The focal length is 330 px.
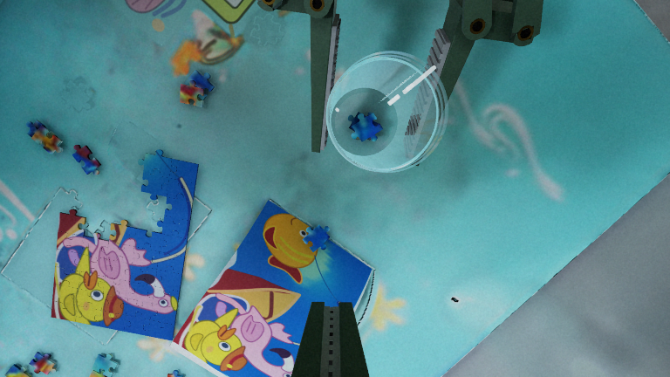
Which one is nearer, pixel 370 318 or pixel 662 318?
pixel 662 318

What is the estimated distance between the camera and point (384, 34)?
0.774 ft

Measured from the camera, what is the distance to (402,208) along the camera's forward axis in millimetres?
257

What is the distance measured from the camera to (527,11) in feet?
0.421

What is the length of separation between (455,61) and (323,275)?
175 millimetres

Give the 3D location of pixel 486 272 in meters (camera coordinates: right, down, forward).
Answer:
(0.123, 0.069, 0.266)

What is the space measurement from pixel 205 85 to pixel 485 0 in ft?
0.625

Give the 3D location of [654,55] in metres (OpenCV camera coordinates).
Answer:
(0.233, -0.097, 0.238)

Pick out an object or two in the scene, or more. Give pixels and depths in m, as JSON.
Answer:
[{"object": "clear plastic tube", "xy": [399, 92], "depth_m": 0.191}, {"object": "partly built jigsaw puzzle", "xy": [121, 261], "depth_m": 0.262}]

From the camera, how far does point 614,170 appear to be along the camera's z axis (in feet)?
0.827

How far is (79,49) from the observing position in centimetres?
23.8

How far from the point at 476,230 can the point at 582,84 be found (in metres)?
0.133

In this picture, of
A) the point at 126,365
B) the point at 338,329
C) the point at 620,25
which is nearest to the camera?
the point at 338,329

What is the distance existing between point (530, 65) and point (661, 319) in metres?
0.181

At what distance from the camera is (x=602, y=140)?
0.815ft

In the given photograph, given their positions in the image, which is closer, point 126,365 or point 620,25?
point 620,25

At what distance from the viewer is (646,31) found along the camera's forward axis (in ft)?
0.772

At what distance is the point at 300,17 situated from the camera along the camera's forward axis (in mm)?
234
